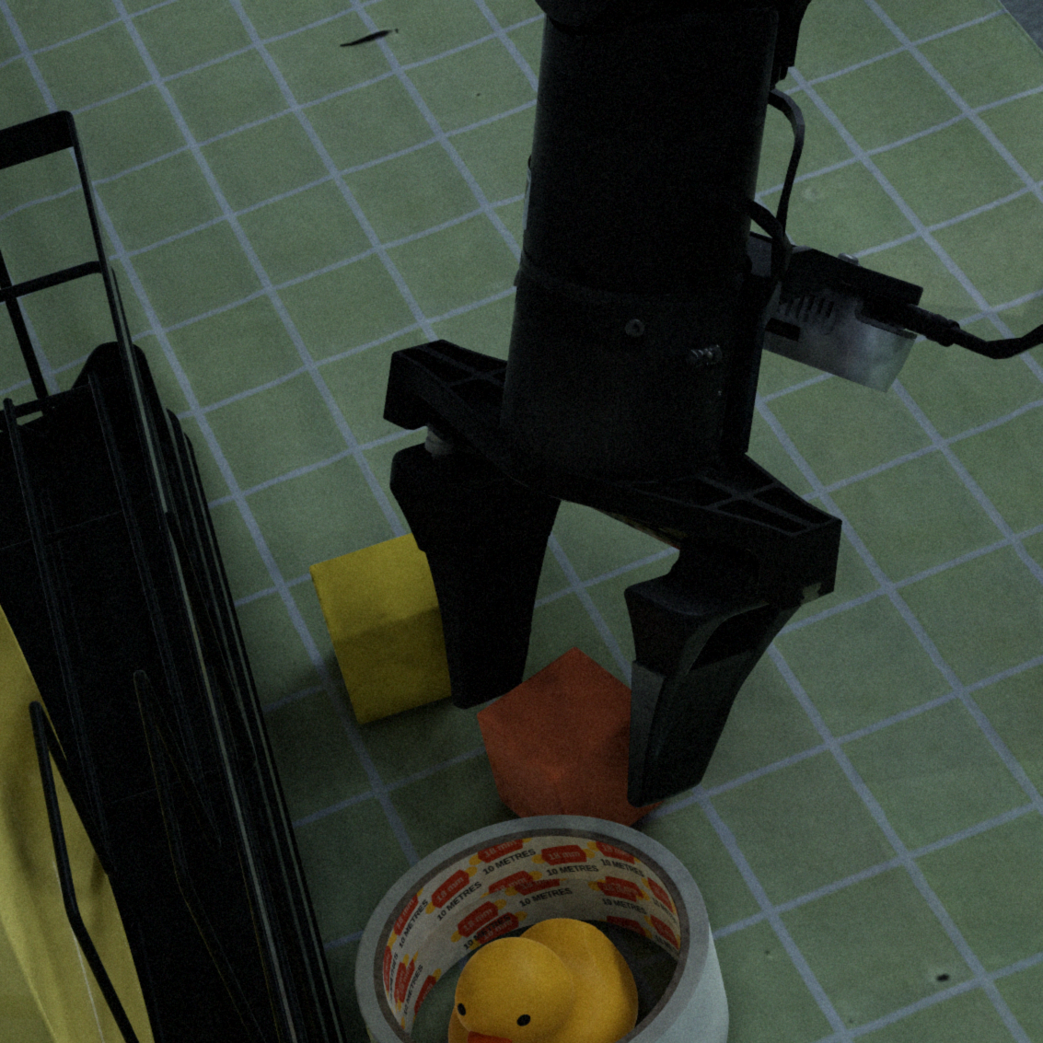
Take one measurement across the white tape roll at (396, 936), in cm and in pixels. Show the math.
Real size ~ 8.9 cm
Edge pixels: (363, 1020), (711, 933)
Size in the image = sqrt((711 - 363)**2 + (1020 - 933)**2) = 359 px
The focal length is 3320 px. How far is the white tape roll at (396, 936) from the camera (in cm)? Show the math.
Distance = focal length * real size / size in the image = 3320 * 8.9 / 359 = 82.3 cm
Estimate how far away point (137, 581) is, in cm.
100.1
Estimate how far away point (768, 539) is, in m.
0.822
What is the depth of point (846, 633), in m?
0.944
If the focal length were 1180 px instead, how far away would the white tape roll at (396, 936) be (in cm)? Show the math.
Distance = focal length * real size / size in the image = 1180 * 8.9 / 359 = 29.3 cm
